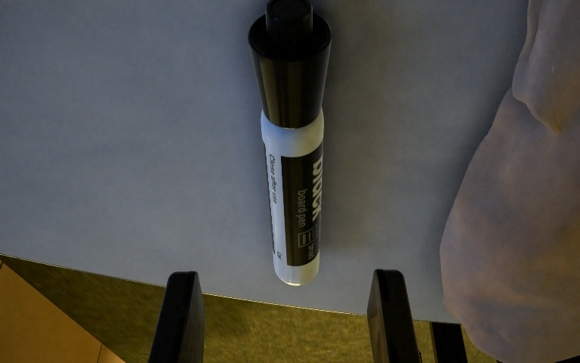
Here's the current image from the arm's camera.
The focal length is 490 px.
**depth check: point x=19, y=174 beyond the marker located at x=289, y=172?**
Yes

**How far are point x=283, y=193 and the marker located at x=289, y=172 from each other? Roughly is fine. Answer in a sentence.**
The segment joining point x=283, y=193 and the marker located at x=289, y=172 has a length of 0.01 meters.

**How big is the depth gap between point x=153, y=277 and point x=283, y=193? Roughly is fine. Answer in a sentence.**
The range offset of point x=153, y=277 beyond point x=283, y=193 is 0.09 meters.

**Say the depth of point x=511, y=255. Roughly is fine. Answer in a sentence.**
Point x=511, y=255 sits 0.16 meters from the camera.

**Is point x=501, y=218 more than 0.25 meters from where the picture was taken?**
No

**Distance from camera to point x=377, y=159: does it exceed 0.28 meters?**
No

**does the camera sit more than 0.4 meters from point x=534, y=296**
No

